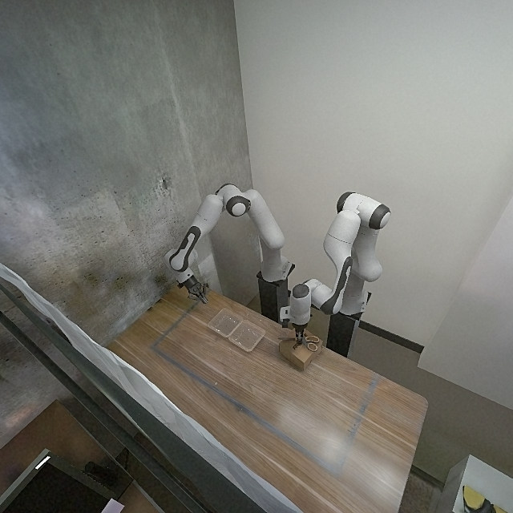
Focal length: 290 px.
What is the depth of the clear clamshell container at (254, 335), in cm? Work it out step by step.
Real size ≈ 28.6 cm
Edge pixels: (215, 315), (258, 342)
Size in pixels = √((258 − 215)² + (342 − 315)²) = 51 px
Distance = focal length × real size ÷ size in pixels = 290 × 28.6 ÷ 51 = 162.6 cm
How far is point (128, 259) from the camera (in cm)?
154.8
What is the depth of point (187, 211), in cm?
179.4
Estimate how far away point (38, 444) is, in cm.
130.7
